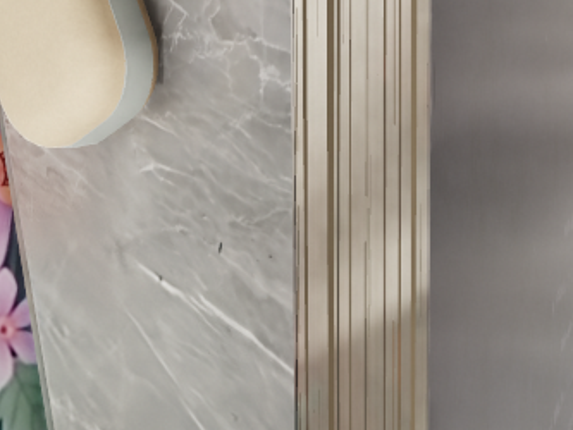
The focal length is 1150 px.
which one is more distant point (353,62) or point (240,241)
Answer:
point (240,241)
quick q: the book located at (436,319) farther from cam than point (286,238)?
Answer:
no
Need depth of point (124,399) from the camera.
Answer:
52.6 cm
Which one is less deep in the scene, point (554,145) or point (123,296)?
Answer:
point (554,145)
I want to know how far point (217,152) is from the camera.
Answer:
45.8 cm
What is the direct line distance between the book located at (436,319) and point (353,62)?
Answer:
2.5 cm
